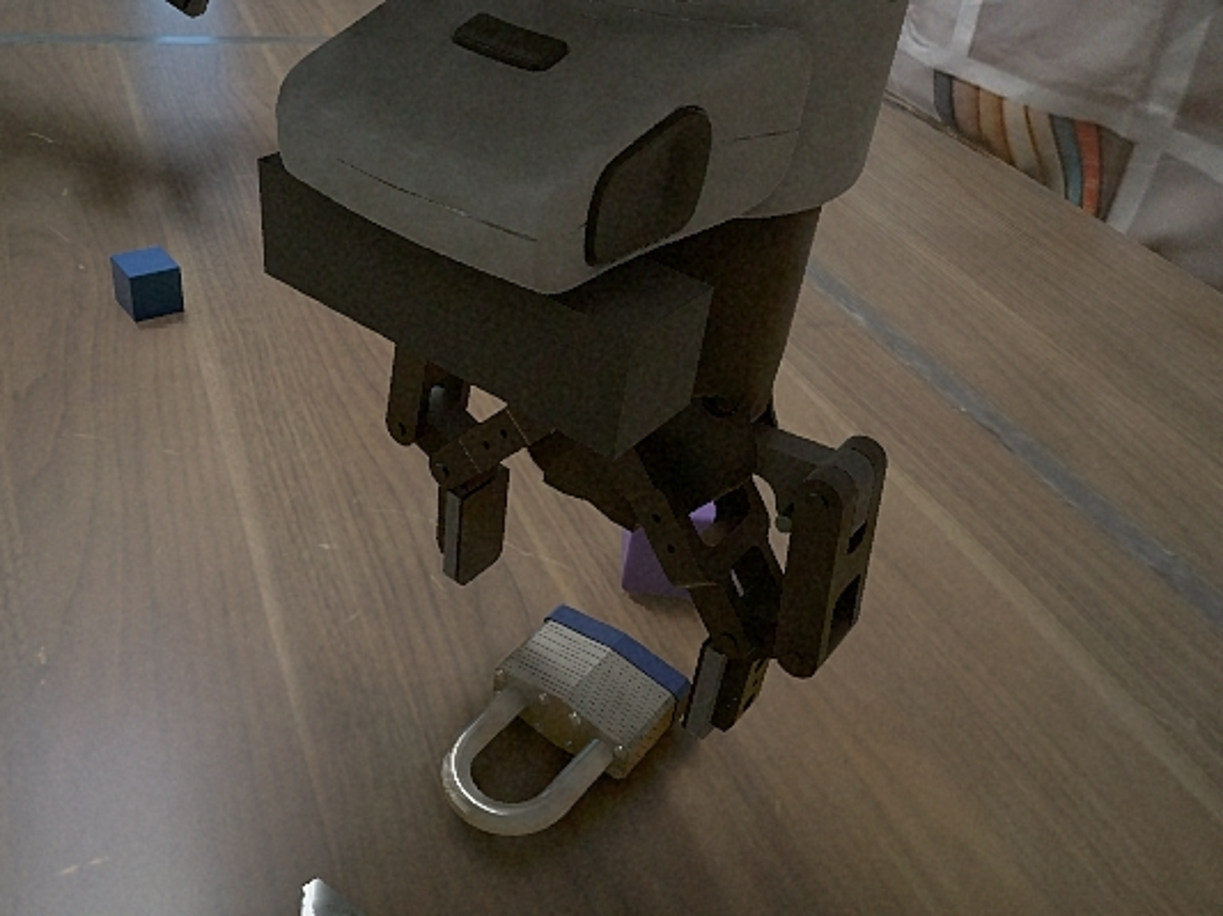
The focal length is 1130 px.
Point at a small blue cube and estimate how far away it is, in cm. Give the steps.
Location: (161, 292)
Edges: (141, 250), (155, 318)
Size in the image = sqrt((155 - 141)**2 + (318 - 250)**2) = 69 px
Real size ~ 3.4 cm
Depth = focal length * real size / size in the image = 1130 * 3.4 / 69 = 55.7 cm
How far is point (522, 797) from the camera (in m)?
0.353
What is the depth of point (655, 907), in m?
0.328
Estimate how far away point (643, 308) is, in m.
0.190
